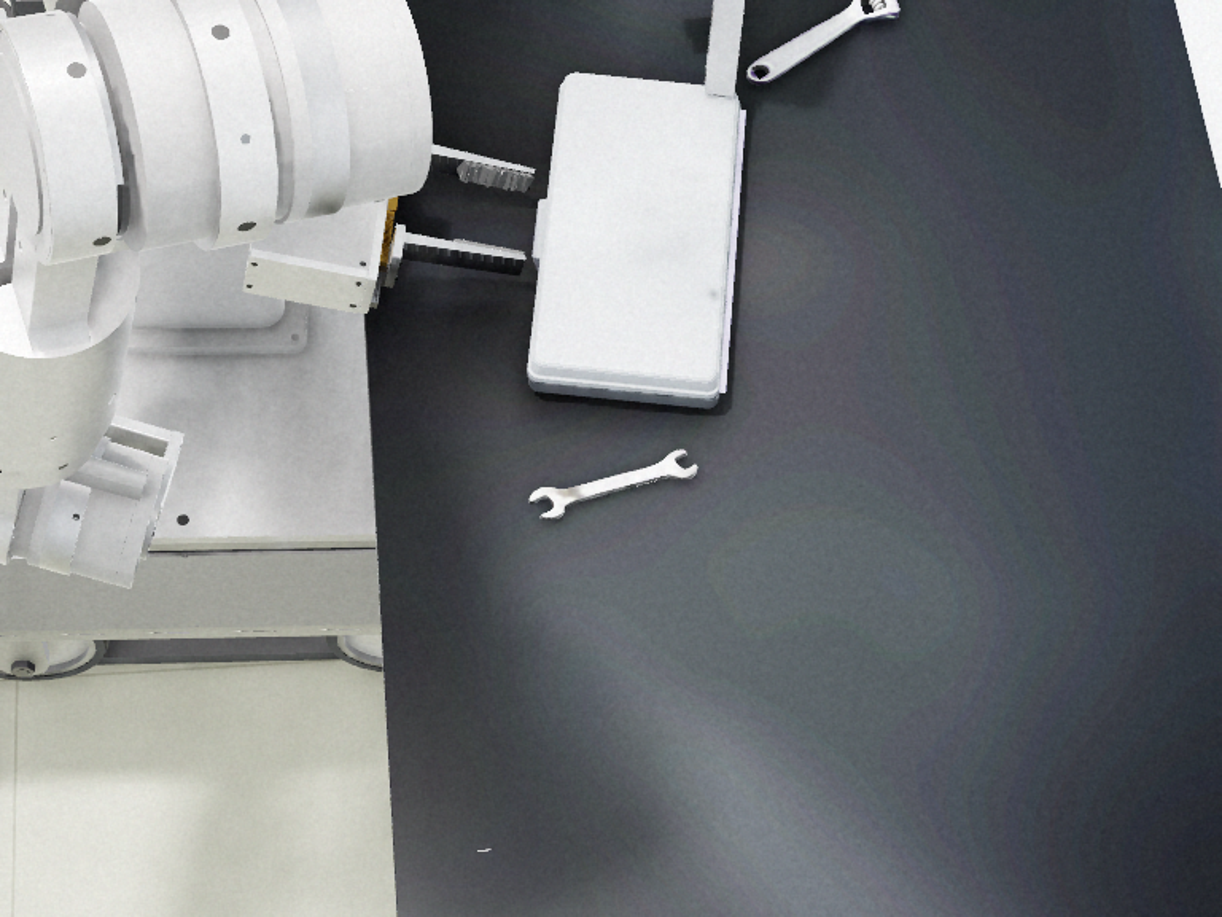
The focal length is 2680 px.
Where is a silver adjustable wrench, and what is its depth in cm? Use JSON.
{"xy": [797, 53], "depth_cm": 190.5}
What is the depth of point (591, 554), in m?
1.702
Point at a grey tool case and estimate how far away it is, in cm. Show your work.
Position in the image: (645, 252)
Edges: (534, 233), (736, 247)
Apparent size = sqrt((736 - 534)^2 + (247 - 233)^2) = 202 px
Actual size: about 13.6 cm
Distance = focal length * actual size / apparent size = 2680 * 13.6 / 202 = 180.4 cm
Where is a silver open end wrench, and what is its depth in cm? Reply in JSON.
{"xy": [640, 478], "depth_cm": 172.6}
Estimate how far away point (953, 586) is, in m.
1.705
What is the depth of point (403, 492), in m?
1.717
